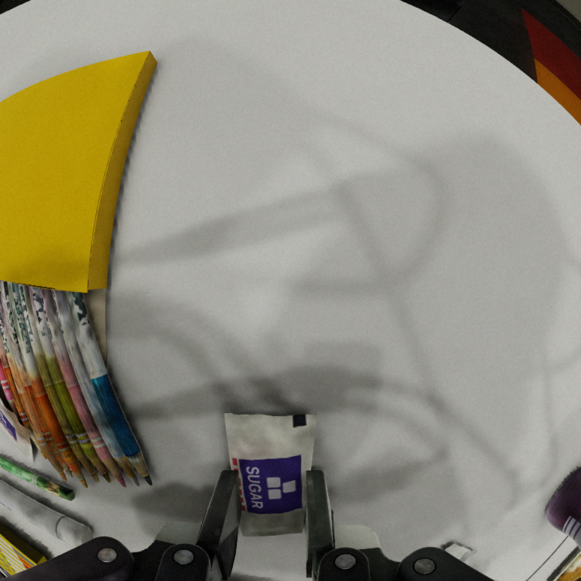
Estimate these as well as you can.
What's the camera depth reading for point (494, 209)? About 3.5 inches
Distance from point (186, 393) to point (135, 439)? About 1.2 inches
Say how far the green pencil at (49, 488) is from the sugar packet at (22, 435). About 1.3 inches
